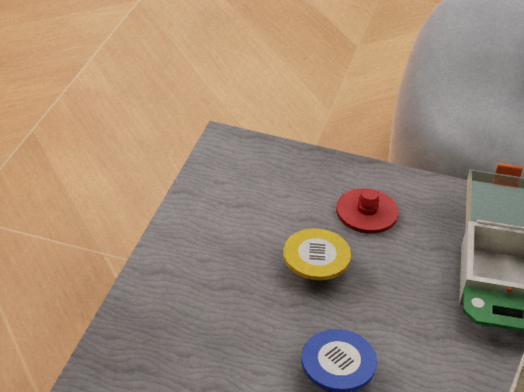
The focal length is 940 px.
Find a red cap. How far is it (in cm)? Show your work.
Position in the image: (353, 210)
Endpoints: (336, 211), (398, 211)
Size in the image = 398 - 336 = 62 px
True size ~ 6.0 cm
Depth = focal length * true size / size in the image = 940 * 6.0 / 62 = 91.0 cm
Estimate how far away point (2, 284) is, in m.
1.16
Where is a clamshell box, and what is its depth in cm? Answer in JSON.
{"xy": [502, 269], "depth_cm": 86.7}
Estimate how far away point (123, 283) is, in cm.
81.8
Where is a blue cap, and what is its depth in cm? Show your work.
Position in the image: (340, 352)
Endpoints: (300, 360), (377, 360)
Size in the image = 377 - 300 = 77 px
True size ~ 6.1 cm
Depth = focal length * true size / size in the image = 940 * 6.1 / 77 = 74.5 cm
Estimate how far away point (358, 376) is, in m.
0.73
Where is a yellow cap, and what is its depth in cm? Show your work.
Position in the image: (309, 260)
Endpoints: (283, 254), (350, 254)
Size in the image = 350 - 283 = 67 px
True size ~ 6.0 cm
Depth = focal length * true size / size in the image = 940 * 6.0 / 67 = 84.2 cm
